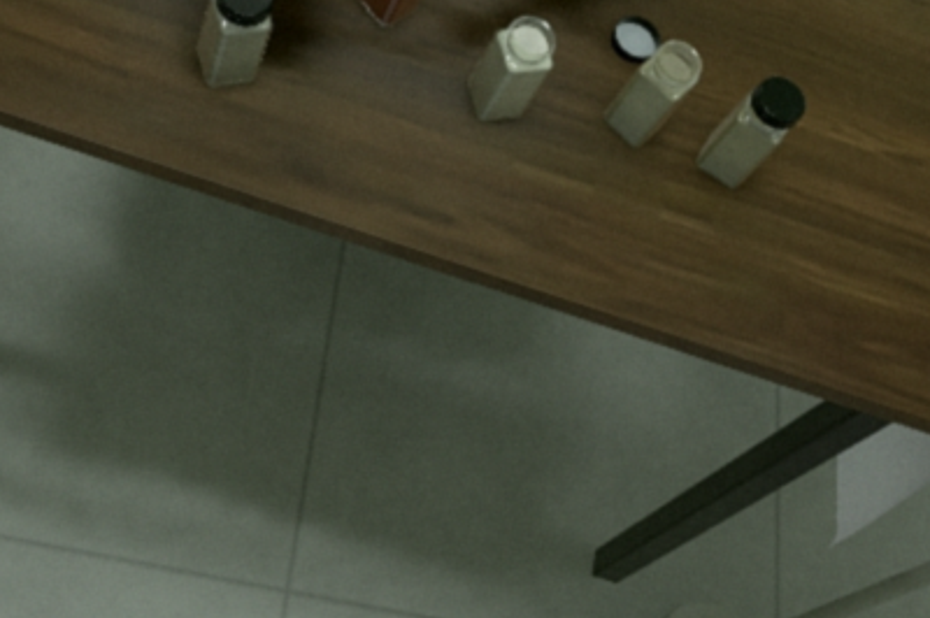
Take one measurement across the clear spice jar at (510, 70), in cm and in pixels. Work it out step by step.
Actual span ≈ 5.0 cm
Opposite edges: (483, 54), (539, 88)
Apparent span = √((539 − 483)² + (88 − 54)²) = 66 px
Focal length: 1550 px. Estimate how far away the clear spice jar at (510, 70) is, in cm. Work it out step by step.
Depth = focal length × actual span ÷ apparent span = 1550 × 5.0 ÷ 66 = 117.4 cm
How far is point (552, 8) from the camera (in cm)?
130.5
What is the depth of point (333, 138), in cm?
119.3
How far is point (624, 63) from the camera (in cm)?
129.6
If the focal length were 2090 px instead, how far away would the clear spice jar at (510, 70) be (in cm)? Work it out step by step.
Depth = focal length × actual span ÷ apparent span = 2090 × 5.0 ÷ 66 = 158.3 cm
